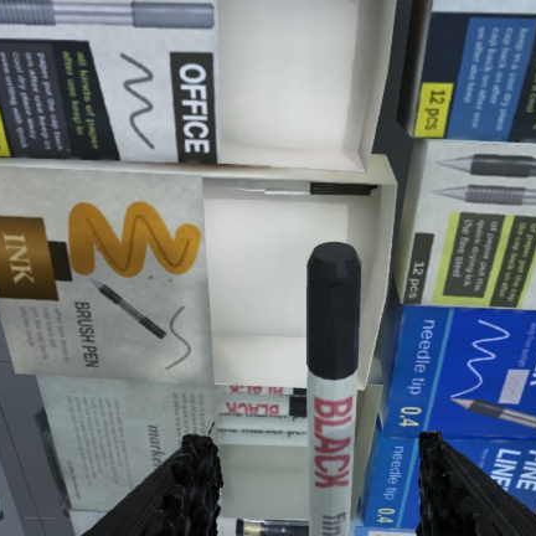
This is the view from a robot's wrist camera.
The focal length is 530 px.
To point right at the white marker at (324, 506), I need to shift zero centimetres to the right and three centimetres down.
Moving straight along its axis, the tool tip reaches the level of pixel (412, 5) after fourteen centimetres.
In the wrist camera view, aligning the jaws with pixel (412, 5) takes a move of three centimetres to the right and eight centimetres up.
